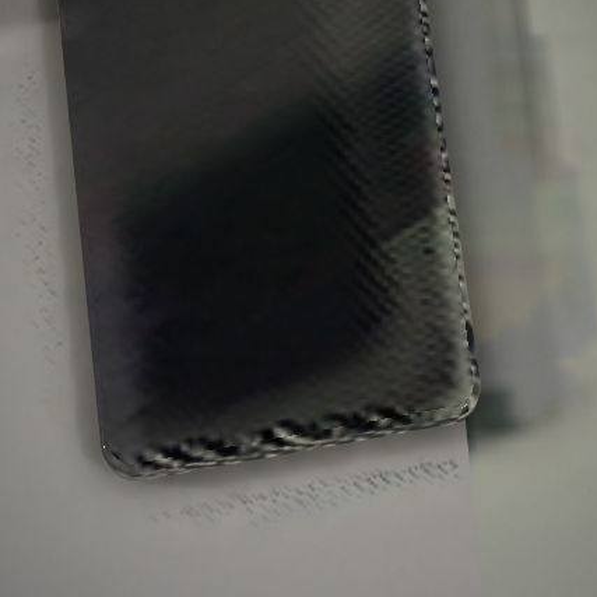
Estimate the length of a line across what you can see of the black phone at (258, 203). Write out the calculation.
Actual span ~ 9.5 cm
Endpoints: (78, 221), (451, 184)
Span in pixels = sqrt((451 - 78)**2 + (221 - 184)**2) = 375 px
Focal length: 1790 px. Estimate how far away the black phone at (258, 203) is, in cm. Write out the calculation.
Depth = focal length * actual span / span in pixels = 1790 * 9.5 / 375 = 45.3 cm
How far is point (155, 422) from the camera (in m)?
0.431
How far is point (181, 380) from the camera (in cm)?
43.6
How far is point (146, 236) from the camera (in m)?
0.450
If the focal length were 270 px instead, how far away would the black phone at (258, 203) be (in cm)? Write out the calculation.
Depth = focal length * actual span / span in pixels = 270 * 9.5 / 375 = 6.8 cm
